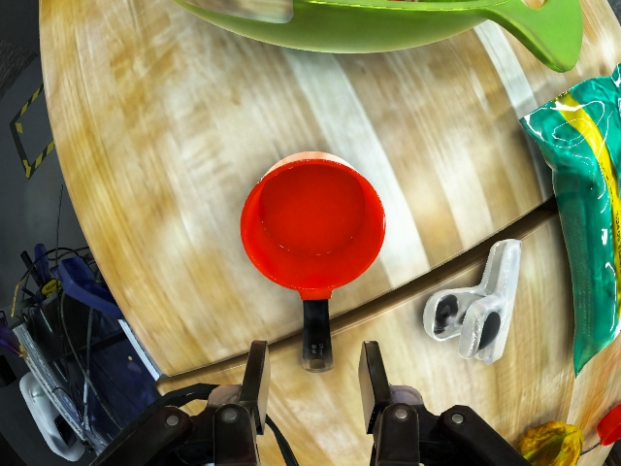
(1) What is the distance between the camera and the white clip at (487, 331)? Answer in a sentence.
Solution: The depth is 4.9 in.
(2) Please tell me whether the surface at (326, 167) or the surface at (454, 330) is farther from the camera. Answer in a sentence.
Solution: The surface at (454, 330) lies farther out.
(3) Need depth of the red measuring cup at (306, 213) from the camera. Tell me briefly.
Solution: 5.8 in, roughly.
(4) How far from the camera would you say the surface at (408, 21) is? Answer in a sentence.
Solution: I'd say 2.5 in.
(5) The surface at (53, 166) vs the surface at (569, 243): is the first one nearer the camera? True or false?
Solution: false
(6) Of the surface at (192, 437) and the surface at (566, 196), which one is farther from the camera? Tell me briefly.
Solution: Probably the surface at (566, 196).
